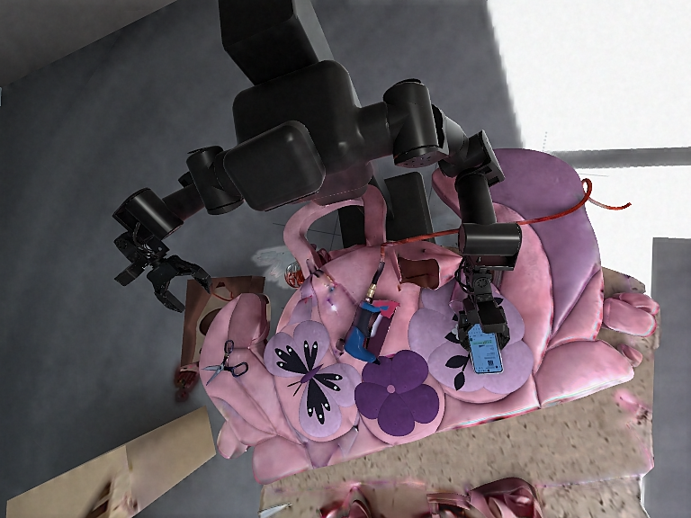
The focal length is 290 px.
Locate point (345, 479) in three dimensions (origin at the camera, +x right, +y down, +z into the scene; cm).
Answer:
(-0.2, 76.0, 100.0)

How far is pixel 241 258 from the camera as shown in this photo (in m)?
2.342

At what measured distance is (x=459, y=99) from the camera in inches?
78.79

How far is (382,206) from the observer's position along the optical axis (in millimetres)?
1000

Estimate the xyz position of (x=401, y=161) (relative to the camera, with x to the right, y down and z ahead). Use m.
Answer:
(0.105, -0.182, 0.542)

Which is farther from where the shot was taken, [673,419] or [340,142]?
[673,419]

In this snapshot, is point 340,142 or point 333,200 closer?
point 340,142

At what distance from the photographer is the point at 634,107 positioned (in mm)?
1709

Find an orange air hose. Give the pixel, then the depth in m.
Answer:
(591, 200), 1.029 m

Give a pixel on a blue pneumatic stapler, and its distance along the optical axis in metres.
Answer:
[354,342], 0.907 metres

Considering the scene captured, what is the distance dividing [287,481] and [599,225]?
206.7cm

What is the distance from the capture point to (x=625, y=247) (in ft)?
5.395

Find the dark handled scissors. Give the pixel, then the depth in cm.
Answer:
(211,368), 109.4 cm

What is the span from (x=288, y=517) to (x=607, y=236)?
2113 millimetres

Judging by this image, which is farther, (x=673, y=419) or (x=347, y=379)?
(x=673, y=419)

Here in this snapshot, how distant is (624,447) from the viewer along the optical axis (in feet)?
2.637

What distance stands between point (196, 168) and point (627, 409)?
4.207 feet

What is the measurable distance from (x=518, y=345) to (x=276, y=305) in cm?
172.4

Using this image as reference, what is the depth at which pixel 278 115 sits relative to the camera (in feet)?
1.835

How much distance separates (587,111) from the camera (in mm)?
1775
